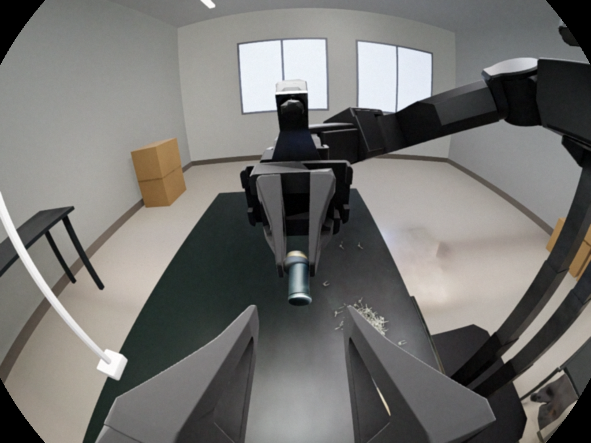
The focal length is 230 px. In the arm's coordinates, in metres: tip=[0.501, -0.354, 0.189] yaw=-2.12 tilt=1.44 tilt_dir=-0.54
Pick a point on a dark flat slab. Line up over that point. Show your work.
Dark flat slab: at (427, 333)
Where the gripper would land: (304, 419)
Gap right in the image ≈ 0.230 m
Gap up in the image ≈ 0.130 m
Image right, in the arm's axes = (cos(yaw), sin(yaw)) = (cos(-2.12), sin(-2.12)) = (-0.522, -0.853)
Image up, in the arm's axes = (-sin(yaw), cos(yaw)) = (0.853, -0.522)
Move = gap right × image right + gap up × image up = 0.230 × (-0.522, -0.853) + 0.130 × (0.853, -0.522) = (-0.009, -0.264) m
Goal = tip + move = (0.501, -0.354) + (-0.009, -0.264) = (0.492, -0.618) m
Distance to move = √((-0.009)² + (-0.264)²) = 0.264 m
Already lined up (within 0.02 m)? 0.264 ≥ 0.02, so no
